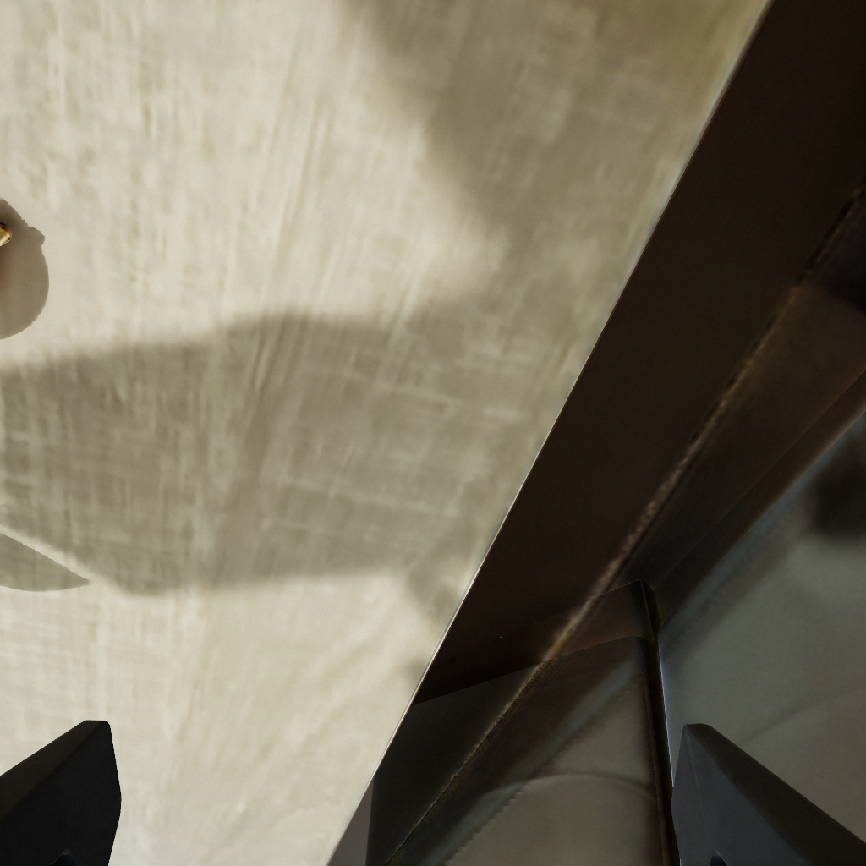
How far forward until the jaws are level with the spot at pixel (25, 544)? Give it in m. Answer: 0.152 m along the approach axis.
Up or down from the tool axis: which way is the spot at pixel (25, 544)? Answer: The gripper should go down.
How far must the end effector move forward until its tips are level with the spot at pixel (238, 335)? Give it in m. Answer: 0.126 m along the approach axis.
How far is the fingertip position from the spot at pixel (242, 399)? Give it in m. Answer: About 0.140 m straight-line.
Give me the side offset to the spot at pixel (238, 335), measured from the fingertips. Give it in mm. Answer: Just about 42 mm to the left.
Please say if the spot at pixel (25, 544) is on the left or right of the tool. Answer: Left, as far as I can tell.
